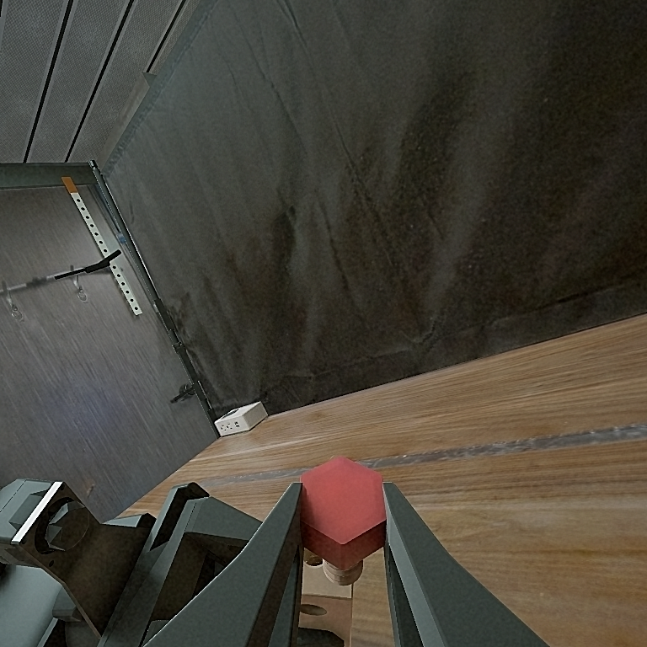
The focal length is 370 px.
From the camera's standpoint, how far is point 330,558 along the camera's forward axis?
0.294 feet

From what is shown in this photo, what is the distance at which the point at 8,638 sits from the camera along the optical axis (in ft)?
0.634

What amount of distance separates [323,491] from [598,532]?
24.4 cm

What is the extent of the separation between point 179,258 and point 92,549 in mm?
952

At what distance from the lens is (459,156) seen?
1.815 feet

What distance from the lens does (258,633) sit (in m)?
0.052

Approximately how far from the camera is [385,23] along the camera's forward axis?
1.820ft

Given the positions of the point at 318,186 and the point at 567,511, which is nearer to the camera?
the point at 567,511

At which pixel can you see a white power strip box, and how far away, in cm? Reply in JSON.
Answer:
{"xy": [240, 415], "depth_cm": 91.8}

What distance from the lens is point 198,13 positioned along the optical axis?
2.398ft

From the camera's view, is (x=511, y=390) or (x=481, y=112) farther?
(x=481, y=112)

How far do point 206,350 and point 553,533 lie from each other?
997 millimetres

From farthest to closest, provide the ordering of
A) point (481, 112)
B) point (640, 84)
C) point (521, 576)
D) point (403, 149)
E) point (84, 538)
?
point (403, 149), point (481, 112), point (640, 84), point (521, 576), point (84, 538)

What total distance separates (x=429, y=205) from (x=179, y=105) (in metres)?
0.629

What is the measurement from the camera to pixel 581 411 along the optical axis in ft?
1.176

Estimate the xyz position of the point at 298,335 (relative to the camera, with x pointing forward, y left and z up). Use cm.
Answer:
(85.3, 5.8, -2.8)

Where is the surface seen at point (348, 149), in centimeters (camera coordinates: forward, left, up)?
(64.4, -4.4, 30.6)

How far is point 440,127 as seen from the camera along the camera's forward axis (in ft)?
1.825

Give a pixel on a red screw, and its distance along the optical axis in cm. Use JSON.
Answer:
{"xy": [341, 525], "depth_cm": 8.8}
